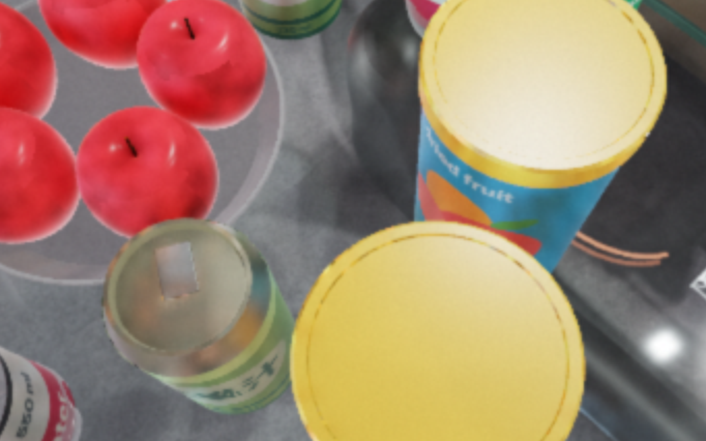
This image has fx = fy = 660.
Give me the range from the camera to the green can near x=199, y=284. In cm, please. Leave out the unit. 26.1
Okay, the yellow chips can near x=454, y=404 versus the blue canister near x=547, y=148: which one's closer to the camera? yellow chips can
For the log: distance between the blue canister near x=547, y=148 and the green can near x=199, y=284? In cm, please. Leave out the unit. 14.6
What's the depth to point x=116, y=168? In cm, please. Leave out the unit. 33.3
what depth is point x=384, y=319 at
In cm, please. Leave out the unit. 16.0
When you look at this photo, can you tell me which of the two, point x=23, y=75 or point x=560, y=437, is positioned farther away from the camera that took it? point x=23, y=75
